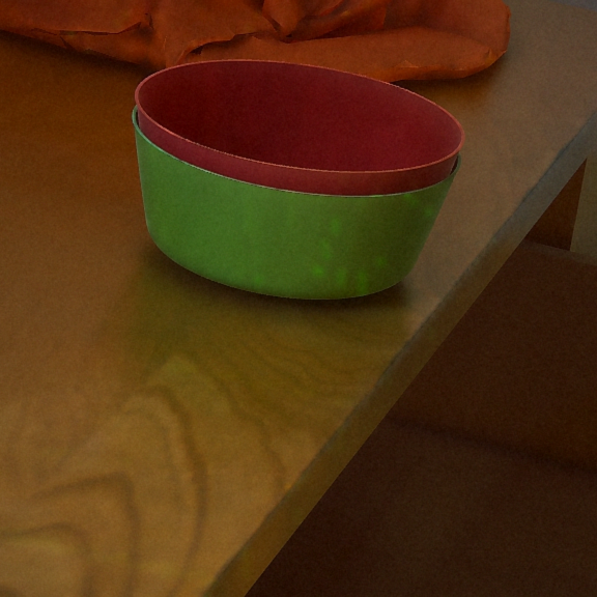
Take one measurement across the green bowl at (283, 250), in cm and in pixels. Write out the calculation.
Actual size ≈ 10.3 cm
Edges: (142, 191), (430, 233)
Size in the image = √((430 − 142)² + (233 − 191)²) = 291 px
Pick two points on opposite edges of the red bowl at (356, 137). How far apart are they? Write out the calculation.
Actual size ≈ 11.8 cm
Edges: (136, 104), (459, 150)
Size in the image = √((459 − 136)² + (150 − 104)²) = 326 px
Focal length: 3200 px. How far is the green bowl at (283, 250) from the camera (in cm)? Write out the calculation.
Depth = focal length × actual size / size in the image = 3200 × 10.3 / 291 = 113.3 cm
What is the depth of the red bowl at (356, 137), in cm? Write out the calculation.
Depth = focal length × actual size / size in the image = 3200 × 11.8 / 326 = 115.8 cm
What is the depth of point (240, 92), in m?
1.196
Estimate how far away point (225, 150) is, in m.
1.197
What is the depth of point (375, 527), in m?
1.474
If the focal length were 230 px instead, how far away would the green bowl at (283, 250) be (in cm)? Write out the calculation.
Depth = focal length × actual size / size in the image = 230 × 10.3 / 291 = 8.1 cm
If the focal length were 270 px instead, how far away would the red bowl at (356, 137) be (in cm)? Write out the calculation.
Depth = focal length × actual size / size in the image = 270 × 11.8 / 326 = 9.8 cm
